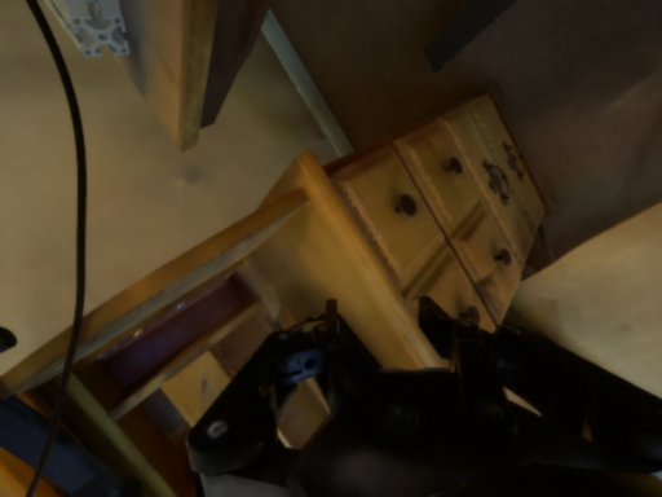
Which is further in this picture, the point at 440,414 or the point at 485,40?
the point at 485,40

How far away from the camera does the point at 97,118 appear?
658 mm

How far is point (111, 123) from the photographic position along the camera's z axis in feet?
2.204

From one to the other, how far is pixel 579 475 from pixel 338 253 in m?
0.260

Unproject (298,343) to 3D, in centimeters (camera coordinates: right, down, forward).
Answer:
(-1.6, 4.5, 11.7)

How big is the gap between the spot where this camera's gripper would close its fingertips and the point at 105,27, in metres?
0.331

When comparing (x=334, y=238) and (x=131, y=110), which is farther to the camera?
(x=131, y=110)

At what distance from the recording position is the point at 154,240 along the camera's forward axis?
0.664 metres

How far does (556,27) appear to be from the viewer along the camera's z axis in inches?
22.40

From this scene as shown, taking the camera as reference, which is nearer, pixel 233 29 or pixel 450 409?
pixel 450 409

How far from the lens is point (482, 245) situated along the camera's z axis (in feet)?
1.419

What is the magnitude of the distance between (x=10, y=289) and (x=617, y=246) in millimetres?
1149

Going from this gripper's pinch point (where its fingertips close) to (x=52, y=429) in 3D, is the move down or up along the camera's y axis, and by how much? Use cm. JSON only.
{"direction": "down", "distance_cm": 9.7}

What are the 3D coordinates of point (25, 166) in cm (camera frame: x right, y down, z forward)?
(-70.6, -19.0, 56.5)

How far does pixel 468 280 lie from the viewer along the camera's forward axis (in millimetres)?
404

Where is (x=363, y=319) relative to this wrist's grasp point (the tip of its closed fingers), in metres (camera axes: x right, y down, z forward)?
(0.013, 0.053, 0.161)

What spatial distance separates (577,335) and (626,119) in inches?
20.45

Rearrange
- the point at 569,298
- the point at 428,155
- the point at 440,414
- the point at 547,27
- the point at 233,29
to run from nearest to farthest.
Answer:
the point at 440,414 < the point at 233,29 < the point at 428,155 < the point at 569,298 < the point at 547,27

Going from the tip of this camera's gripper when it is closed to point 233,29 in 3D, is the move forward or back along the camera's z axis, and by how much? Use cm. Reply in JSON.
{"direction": "forward", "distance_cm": 2.8}

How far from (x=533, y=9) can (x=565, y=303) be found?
0.678 metres

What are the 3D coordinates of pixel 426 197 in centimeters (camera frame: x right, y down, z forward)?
(15.3, -8.2, 39.4)

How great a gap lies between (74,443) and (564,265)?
2.498ft

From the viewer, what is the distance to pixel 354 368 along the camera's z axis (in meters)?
0.084

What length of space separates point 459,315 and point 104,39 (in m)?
0.506

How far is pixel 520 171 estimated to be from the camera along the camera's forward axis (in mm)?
609

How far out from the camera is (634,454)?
0.066 meters

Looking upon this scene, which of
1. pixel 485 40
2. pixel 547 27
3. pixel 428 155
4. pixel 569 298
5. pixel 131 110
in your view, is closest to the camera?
pixel 428 155
